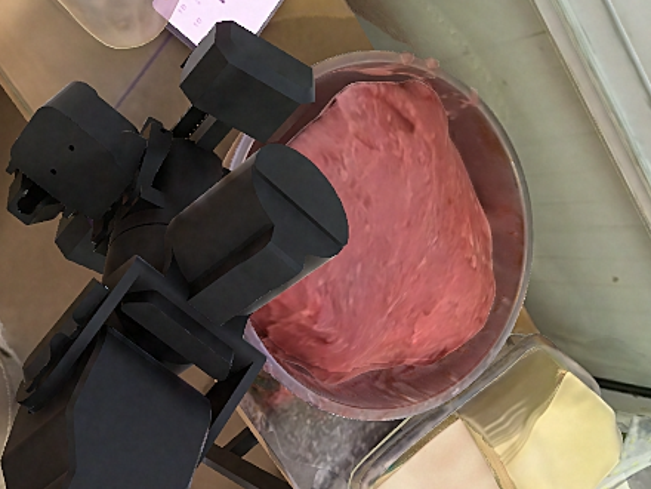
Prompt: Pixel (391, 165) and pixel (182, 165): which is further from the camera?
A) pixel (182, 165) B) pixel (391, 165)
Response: B) pixel (391, 165)

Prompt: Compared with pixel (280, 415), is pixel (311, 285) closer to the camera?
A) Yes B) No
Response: A) Yes

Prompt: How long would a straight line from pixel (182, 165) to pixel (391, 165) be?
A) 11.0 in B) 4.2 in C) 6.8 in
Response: C) 6.8 in

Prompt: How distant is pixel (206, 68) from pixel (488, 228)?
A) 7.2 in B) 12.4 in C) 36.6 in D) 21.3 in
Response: B) 12.4 in

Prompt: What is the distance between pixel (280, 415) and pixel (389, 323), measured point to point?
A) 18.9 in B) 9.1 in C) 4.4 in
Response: C) 4.4 in

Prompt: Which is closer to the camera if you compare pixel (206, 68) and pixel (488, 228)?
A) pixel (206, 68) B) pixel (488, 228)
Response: A) pixel (206, 68)

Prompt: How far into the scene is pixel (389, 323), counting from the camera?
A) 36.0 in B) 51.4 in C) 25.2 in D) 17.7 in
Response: C) 25.2 in

